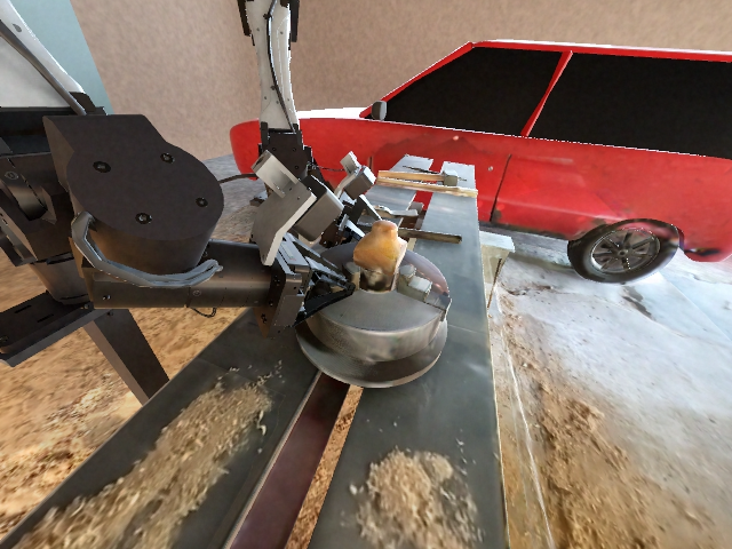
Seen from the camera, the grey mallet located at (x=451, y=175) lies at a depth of 92.2 cm.
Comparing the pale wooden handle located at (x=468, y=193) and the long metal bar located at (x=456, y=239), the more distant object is the pale wooden handle.
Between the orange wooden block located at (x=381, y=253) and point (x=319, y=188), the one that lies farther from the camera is the orange wooden block located at (x=381, y=253).
